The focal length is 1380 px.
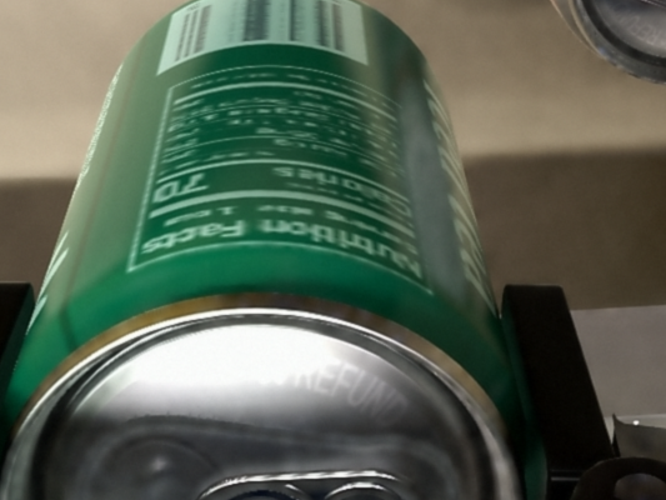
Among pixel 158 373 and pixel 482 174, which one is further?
pixel 482 174

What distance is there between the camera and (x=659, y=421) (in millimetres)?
247

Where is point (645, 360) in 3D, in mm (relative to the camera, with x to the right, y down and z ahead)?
(59, 21, 261)

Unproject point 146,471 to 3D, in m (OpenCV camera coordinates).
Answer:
(-0.019, 0.022, 0.139)

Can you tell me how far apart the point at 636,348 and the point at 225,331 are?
0.15 meters

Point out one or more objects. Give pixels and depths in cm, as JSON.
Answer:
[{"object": "green soda can", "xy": [328, 364], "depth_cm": 13.5}]

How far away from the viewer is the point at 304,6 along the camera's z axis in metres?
0.20

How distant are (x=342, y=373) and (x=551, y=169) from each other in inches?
11.03

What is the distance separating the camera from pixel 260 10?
0.649 feet

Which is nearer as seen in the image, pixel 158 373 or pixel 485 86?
pixel 158 373

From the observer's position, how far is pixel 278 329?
0.13 meters

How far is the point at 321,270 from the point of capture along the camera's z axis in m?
0.13

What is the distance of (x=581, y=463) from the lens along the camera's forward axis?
13.3 cm

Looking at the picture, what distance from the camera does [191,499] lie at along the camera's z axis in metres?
0.14

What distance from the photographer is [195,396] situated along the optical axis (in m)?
0.14

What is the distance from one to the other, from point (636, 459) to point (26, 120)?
0.935 feet

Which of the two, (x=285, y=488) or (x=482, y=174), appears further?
(x=482, y=174)

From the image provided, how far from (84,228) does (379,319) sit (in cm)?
4.2
